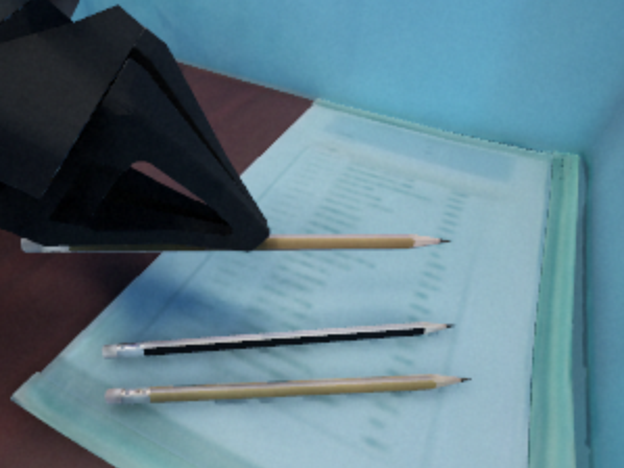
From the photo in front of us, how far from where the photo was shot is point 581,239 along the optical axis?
26.6 centimetres

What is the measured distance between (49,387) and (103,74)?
14.3 centimetres

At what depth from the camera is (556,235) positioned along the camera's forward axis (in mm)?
256

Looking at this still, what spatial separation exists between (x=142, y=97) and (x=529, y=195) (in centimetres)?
27.9

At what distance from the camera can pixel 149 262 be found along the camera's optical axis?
8.73 inches

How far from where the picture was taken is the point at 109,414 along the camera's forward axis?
0.157 m

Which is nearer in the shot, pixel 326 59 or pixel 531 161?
pixel 531 161

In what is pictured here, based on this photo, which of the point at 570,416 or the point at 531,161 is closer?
the point at 570,416

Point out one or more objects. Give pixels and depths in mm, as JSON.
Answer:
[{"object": "natural wood-coloured pencil", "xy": [368, 239], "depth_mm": 168}, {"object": "sharp black pencil", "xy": [142, 347], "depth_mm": 173}]

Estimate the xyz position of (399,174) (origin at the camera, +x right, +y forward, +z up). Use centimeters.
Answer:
(6.7, 29.9, 4.4)

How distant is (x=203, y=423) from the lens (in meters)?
0.158

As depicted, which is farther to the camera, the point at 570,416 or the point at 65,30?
the point at 570,416

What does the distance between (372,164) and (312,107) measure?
3.95 inches

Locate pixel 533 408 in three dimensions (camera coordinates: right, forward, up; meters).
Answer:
(0.101, 0.171, -0.080)

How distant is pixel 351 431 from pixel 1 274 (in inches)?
8.14

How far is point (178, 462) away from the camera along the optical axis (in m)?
0.146

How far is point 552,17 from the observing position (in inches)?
10.76

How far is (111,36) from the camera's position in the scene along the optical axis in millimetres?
111
